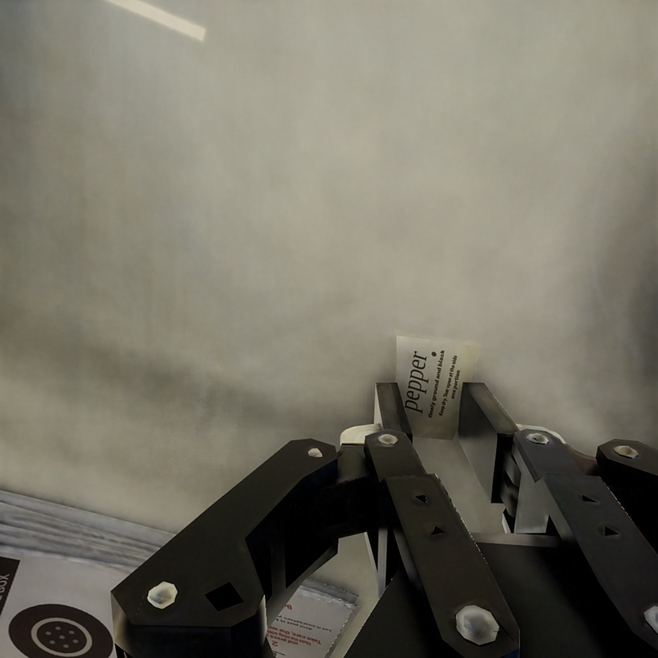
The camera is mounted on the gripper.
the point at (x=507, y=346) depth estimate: 6.2 inches
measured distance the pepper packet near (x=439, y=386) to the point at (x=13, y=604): 7.8 inches
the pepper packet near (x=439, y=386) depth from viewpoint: 6.4 inches
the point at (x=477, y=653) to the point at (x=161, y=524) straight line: 6.4 inches
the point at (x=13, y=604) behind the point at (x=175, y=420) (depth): 1.2 inches
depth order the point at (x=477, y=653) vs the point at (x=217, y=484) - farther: The point at (x=217, y=484)
